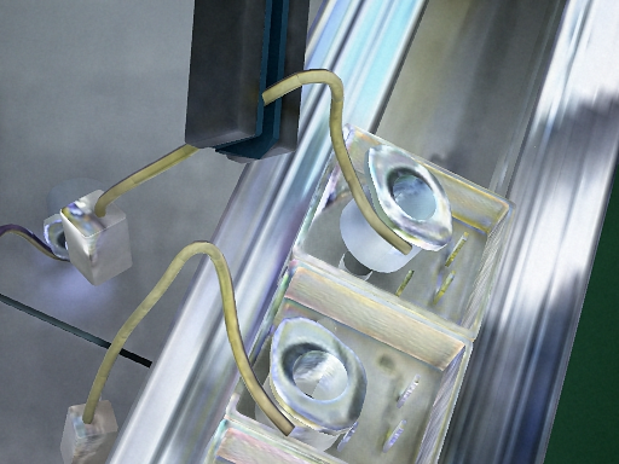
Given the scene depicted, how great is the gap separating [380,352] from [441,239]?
0.122 feet

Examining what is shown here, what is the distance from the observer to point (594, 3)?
0.497 metres

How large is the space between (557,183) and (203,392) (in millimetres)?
137

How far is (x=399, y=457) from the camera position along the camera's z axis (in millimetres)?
375

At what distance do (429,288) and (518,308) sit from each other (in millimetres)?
27

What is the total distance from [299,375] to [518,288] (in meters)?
0.081

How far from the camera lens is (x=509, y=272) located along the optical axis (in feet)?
1.383

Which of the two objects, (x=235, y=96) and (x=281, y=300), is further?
(x=281, y=300)

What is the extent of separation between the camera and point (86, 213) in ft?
1.359

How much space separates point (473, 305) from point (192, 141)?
0.092 meters

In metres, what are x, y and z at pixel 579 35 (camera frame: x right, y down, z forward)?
(0.088, -0.064, 0.486)

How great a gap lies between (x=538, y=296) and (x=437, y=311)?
34 mm

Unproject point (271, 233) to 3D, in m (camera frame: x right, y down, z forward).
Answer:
(-0.010, 0.000, 0.405)

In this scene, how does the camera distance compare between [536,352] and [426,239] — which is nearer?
[426,239]

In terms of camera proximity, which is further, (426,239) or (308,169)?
(308,169)

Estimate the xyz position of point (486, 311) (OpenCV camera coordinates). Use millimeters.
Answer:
(49, 22, 411)

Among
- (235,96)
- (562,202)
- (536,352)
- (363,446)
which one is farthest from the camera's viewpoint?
(562,202)

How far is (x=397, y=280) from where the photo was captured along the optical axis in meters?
0.406

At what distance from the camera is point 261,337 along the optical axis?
0.366 meters

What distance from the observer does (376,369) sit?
0.388 metres

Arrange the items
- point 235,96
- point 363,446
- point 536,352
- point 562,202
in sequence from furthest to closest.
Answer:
point 562,202 → point 536,352 → point 363,446 → point 235,96

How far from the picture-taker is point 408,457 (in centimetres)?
37.6

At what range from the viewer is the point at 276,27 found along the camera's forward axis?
364mm
